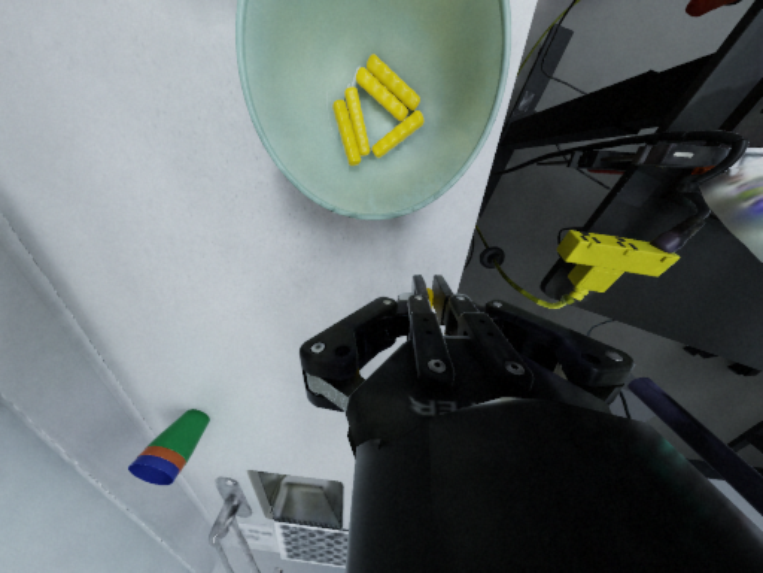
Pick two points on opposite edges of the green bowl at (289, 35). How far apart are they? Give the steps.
True size: about 16.6 cm
Opposite edges: (249, 110), (499, 110)
Size in pixels = 499 - 249 = 250 px
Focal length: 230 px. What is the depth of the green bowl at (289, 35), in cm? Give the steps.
Distance from the camera = focal length * true size / size in pixels = 230 * 16.6 / 250 = 15.3 cm
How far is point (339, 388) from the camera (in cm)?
8.3
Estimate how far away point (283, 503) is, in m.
0.784
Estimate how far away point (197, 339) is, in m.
0.381
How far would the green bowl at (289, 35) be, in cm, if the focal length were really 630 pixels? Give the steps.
Distance from the camera = focal length * true size / size in pixels = 630 * 16.6 / 250 = 41.8 cm
